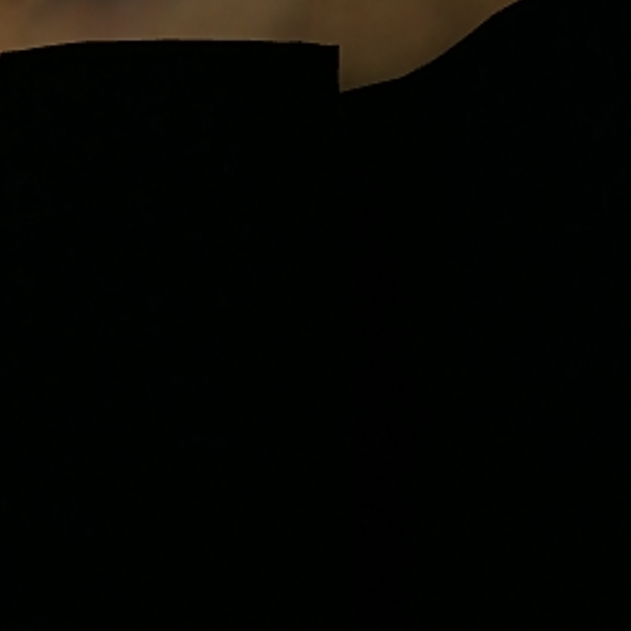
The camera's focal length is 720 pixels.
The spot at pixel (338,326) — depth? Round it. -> Around 15 centimetres.
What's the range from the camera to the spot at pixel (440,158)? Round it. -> Around 16 centimetres.
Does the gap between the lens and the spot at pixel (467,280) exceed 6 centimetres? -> Yes.
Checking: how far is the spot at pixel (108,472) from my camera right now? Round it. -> Around 14 centimetres.
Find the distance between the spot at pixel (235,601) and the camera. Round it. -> Around 14 centimetres.
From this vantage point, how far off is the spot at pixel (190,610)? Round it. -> Around 13 centimetres.
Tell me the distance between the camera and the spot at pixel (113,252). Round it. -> Around 14 centimetres.
